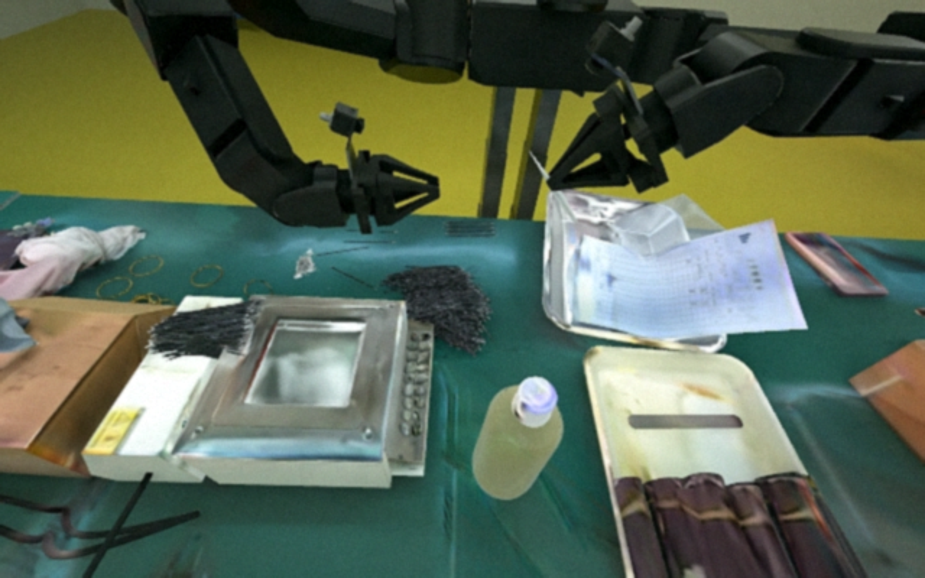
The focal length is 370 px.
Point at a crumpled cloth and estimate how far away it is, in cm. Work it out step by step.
Location: (106, 247)
Opposite edges: (75, 226), (86, 268)
Span in the image = √((86 - 75)² + (268 - 226)²) = 43 px
Actual span ≈ 6.6 cm
Distance = focal length · actual span / span in the image = 370 · 6.6 / 43 = 56.8 cm
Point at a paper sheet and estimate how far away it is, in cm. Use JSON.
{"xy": [720, 291], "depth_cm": 55.0}
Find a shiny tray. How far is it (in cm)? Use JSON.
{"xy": [586, 205], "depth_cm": 73.7}
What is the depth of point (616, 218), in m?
0.732
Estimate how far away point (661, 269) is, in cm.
63.8
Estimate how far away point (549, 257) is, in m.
0.598
